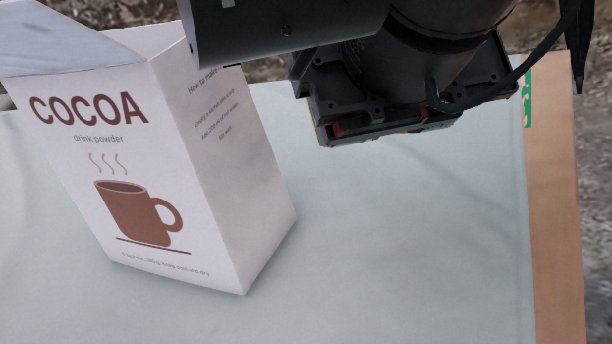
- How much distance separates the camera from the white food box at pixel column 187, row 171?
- Approx. 33.0 cm
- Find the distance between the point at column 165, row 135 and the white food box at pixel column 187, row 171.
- Approx. 2.5 cm
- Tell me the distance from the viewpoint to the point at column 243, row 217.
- Approx. 36.8 cm
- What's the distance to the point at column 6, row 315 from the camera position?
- Approx. 43.2 cm
